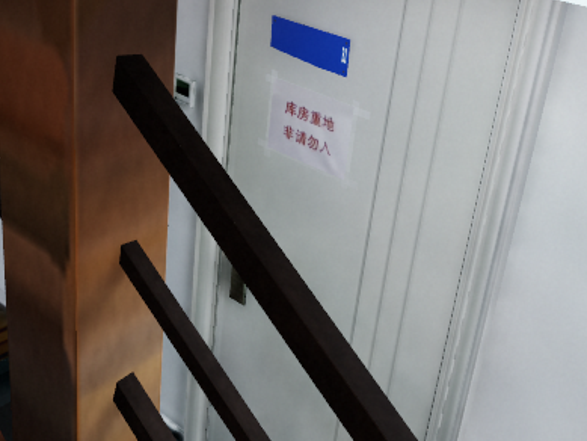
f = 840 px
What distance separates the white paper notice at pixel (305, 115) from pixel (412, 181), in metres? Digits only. 0.40
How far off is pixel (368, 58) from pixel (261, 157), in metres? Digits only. 0.55
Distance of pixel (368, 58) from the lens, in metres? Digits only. 2.30
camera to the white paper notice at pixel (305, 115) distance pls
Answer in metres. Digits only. 2.52
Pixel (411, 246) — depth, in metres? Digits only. 2.42
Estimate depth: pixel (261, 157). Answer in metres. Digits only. 2.69
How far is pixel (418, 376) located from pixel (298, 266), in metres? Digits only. 0.51
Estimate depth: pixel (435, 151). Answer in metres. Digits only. 2.26
